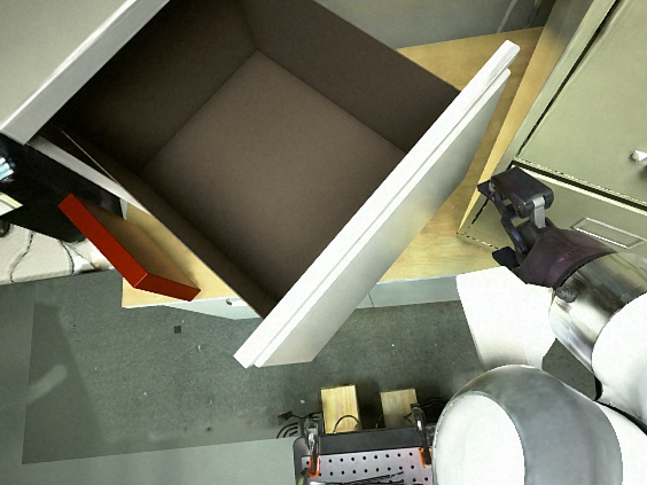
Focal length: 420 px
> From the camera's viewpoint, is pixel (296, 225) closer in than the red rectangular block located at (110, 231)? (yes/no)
Yes
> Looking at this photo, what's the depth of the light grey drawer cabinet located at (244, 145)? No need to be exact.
From the lens, the light grey drawer cabinet located at (244, 145) is about 72 centimeters away.
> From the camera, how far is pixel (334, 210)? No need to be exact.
Pixel (334, 210) is at a depth of 67 centimeters.
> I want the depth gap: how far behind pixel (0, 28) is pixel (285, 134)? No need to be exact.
Along the viewing axis, pixel (285, 134) lies beyond pixel (0, 28) by 27 centimeters.
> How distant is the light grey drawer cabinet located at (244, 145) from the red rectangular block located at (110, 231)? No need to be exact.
distance from the red rectangular block located at (110, 231) to the light grey drawer cabinet located at (244, 145) is roughly 37 centimeters
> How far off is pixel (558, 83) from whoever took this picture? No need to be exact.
From where the picture was taken, pixel (558, 83) is about 41 centimeters away.
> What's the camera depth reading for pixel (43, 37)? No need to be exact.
The depth of pixel (43, 37) is 43 centimeters.
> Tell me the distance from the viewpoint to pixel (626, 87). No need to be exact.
The camera is separated from pixel (626, 87) by 38 centimeters.
